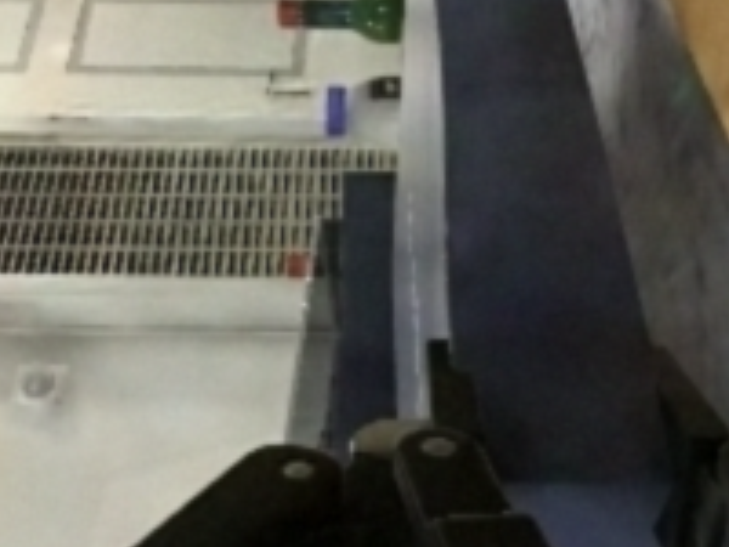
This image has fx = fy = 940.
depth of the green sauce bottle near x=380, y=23 31.0 in
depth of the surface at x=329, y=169 77.5 in
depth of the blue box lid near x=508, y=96 7.9 in
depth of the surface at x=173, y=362 75.2 in
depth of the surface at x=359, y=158 79.4 in
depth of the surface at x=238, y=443 71.4 in
